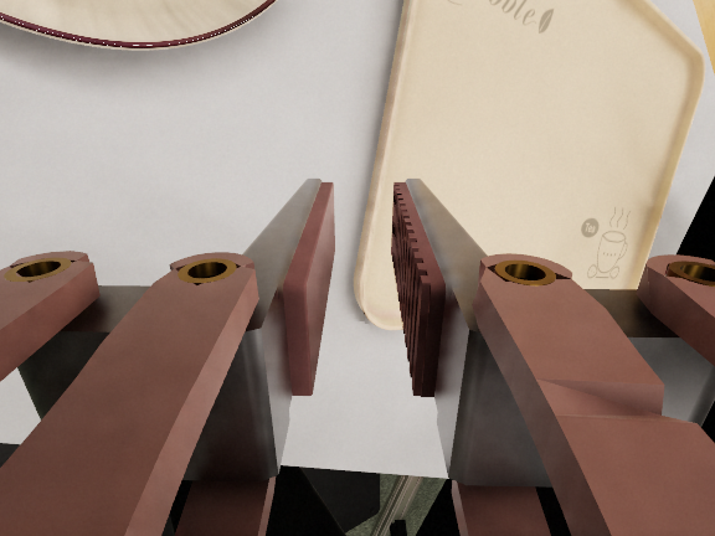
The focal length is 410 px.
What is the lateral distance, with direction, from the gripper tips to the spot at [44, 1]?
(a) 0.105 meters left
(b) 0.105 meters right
a
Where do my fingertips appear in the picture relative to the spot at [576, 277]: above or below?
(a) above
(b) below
a
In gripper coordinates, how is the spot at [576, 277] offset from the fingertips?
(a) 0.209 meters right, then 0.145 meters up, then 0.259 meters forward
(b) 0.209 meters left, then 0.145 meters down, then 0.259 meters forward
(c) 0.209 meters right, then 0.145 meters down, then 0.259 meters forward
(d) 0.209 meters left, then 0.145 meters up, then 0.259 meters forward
c
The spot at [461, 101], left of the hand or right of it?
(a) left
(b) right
b
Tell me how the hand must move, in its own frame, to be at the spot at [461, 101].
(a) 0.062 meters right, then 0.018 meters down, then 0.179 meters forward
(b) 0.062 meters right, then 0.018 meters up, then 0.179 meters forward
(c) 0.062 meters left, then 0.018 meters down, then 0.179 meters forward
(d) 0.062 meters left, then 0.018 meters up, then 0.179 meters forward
b
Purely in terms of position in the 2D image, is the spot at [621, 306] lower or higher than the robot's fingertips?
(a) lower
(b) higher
a
